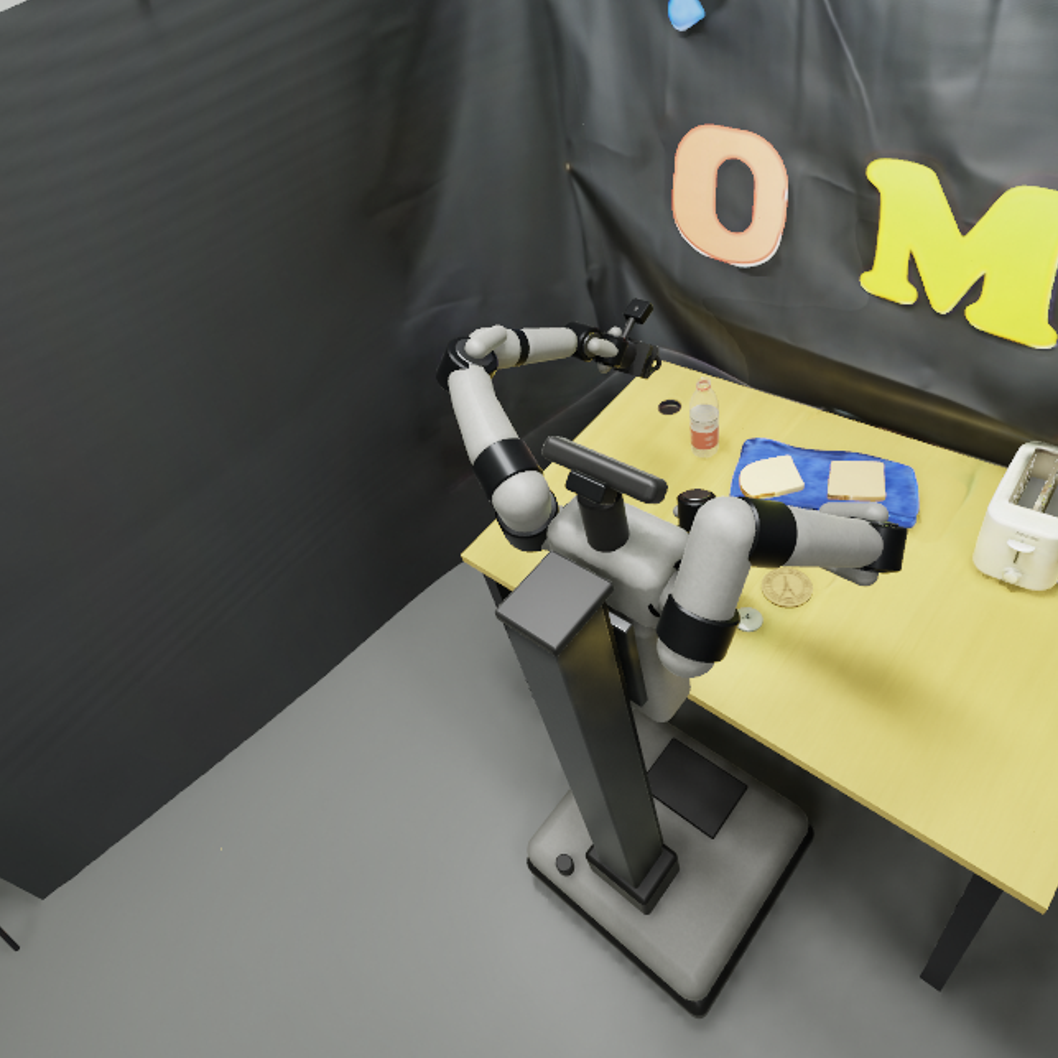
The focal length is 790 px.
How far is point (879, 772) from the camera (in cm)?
126.8
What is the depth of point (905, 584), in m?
1.481
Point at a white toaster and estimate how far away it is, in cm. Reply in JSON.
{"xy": [1009, 535], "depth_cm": 134.8}
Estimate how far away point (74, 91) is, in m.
1.396
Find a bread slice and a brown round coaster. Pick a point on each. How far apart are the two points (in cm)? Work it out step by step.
Bread slice: at (787, 481), depth ≈ 167.2 cm
Brown round coaster: at (780, 591), depth ≈ 153.5 cm
Gap across the image ≈ 22.5 cm
Depth gap = 167.2 − 153.5 = 13.7 cm
Total distance = √(gap across the image² + depth gap²) = √(22.5² + 13.7²) = 26.3 cm
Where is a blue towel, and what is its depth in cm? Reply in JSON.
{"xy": [904, 499], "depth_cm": 157.8}
